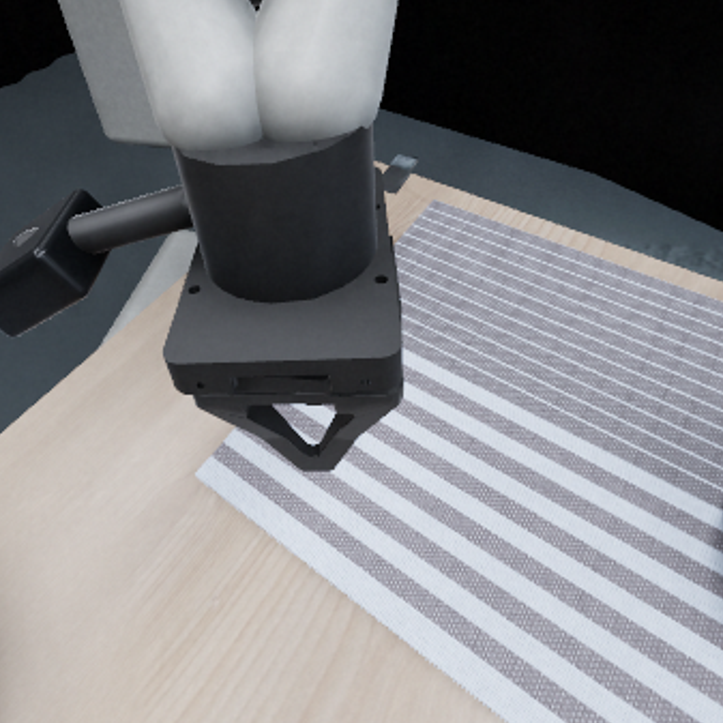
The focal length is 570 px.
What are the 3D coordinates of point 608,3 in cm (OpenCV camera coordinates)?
(50.3, -76.2, 120.4)

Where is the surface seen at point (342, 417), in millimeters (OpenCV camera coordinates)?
(-10, 18, 208)

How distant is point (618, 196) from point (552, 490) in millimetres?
1384

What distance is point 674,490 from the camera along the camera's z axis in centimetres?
35.5

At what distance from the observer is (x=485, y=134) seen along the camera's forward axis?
1.646 metres

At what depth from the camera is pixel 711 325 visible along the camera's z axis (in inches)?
16.60

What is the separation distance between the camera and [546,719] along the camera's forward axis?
292mm

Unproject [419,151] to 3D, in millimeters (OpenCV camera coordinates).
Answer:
(153, -624, 1636)

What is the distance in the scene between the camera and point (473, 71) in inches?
58.24

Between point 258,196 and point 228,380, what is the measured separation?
0.051m

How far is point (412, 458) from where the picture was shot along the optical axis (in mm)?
356

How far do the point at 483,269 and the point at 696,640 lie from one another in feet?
0.794

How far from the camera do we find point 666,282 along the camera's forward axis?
0.443 m

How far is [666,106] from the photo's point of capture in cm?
132.9

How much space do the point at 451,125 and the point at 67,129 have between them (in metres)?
1.264

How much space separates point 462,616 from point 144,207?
0.250m

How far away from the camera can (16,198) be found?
58.61 inches
